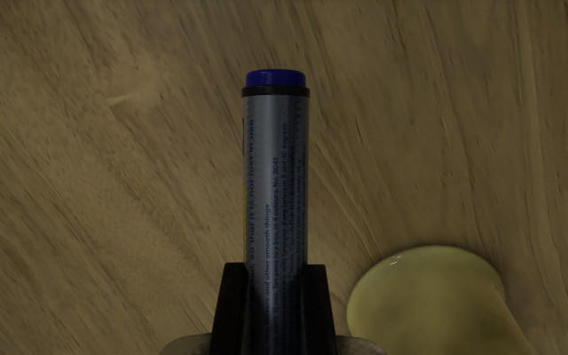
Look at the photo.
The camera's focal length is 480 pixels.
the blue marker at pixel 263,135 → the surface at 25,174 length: 18.6 cm
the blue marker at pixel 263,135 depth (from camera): 12.5 cm
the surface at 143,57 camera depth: 22.7 cm
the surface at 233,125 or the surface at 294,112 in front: the surface at 294,112
